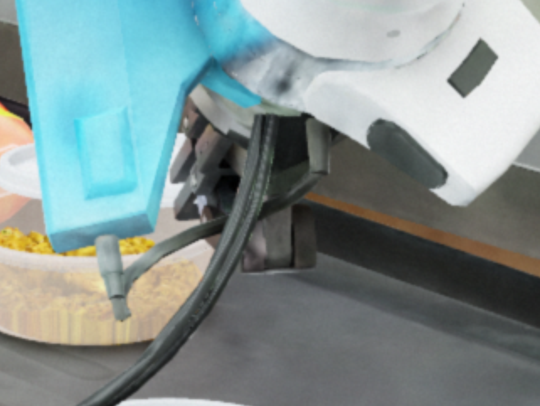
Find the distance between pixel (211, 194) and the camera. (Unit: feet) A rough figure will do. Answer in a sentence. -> Pixel (211, 194) appears at a camera distance of 6 ft.
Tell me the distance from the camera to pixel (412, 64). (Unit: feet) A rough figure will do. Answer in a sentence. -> As far as I can tell, pixel (412, 64) is 5 ft from the camera.
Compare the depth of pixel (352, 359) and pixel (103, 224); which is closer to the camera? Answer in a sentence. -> Between pixel (352, 359) and pixel (103, 224), the lens is nearest to pixel (103, 224).
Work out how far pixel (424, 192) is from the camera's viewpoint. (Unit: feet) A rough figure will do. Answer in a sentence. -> The estimated depth of pixel (424, 192) from the camera is 7 ft.
